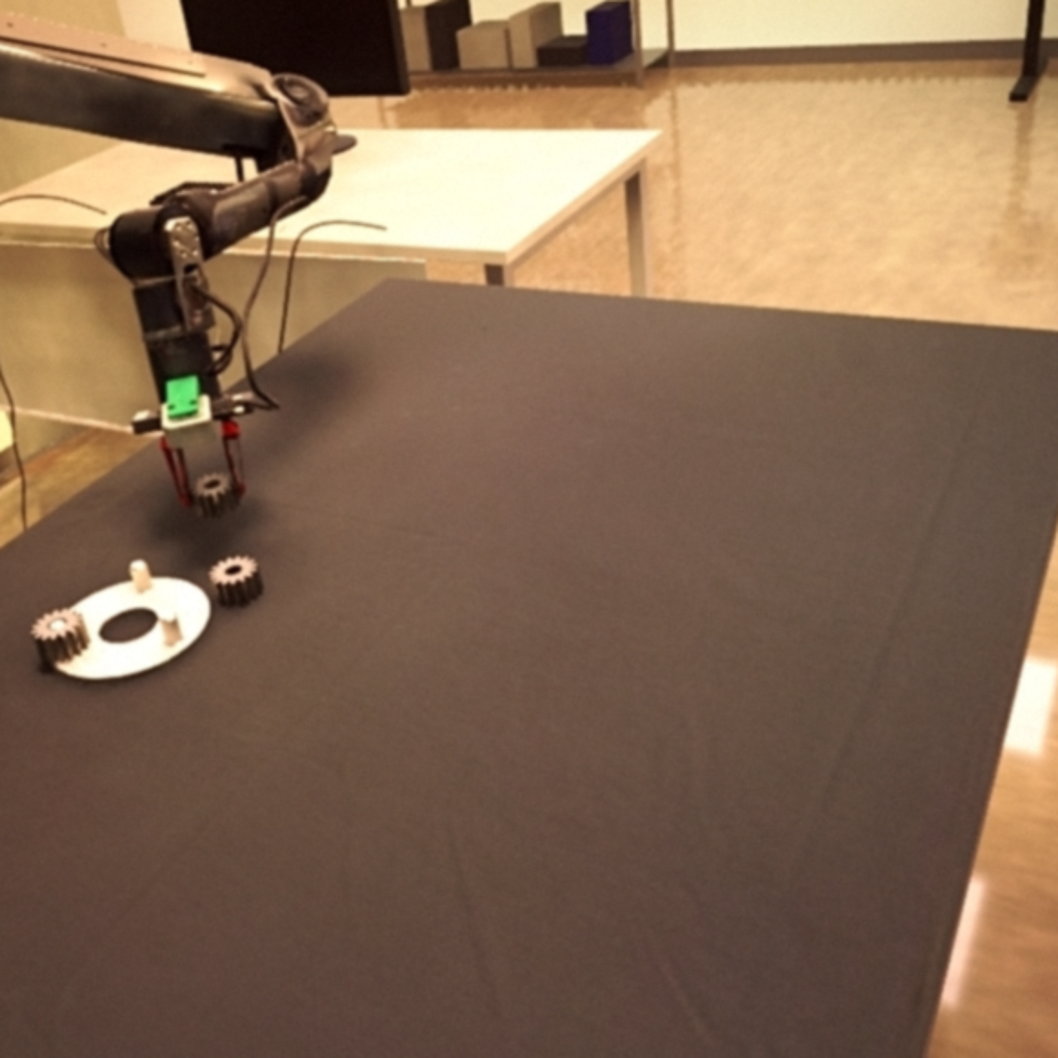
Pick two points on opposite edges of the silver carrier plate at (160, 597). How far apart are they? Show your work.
True size ≈ 13.8 cm
Edge pixels: (65, 677), (193, 585)
Apparent size = √((193 − 65)² + (677 − 585)²) = 158 px
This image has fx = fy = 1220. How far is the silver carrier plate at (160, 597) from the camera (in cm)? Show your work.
Distance from the camera = focal length × true size ÷ apparent size = 1220 × 13.8 ÷ 158 = 106.6 cm
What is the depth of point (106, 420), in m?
2.597
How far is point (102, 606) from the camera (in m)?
1.058
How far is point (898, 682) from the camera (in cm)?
84.6
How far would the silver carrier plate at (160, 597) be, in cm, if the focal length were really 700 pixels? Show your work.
Distance from the camera = focal length × true size ÷ apparent size = 700 × 13.8 ÷ 158 = 61.1 cm
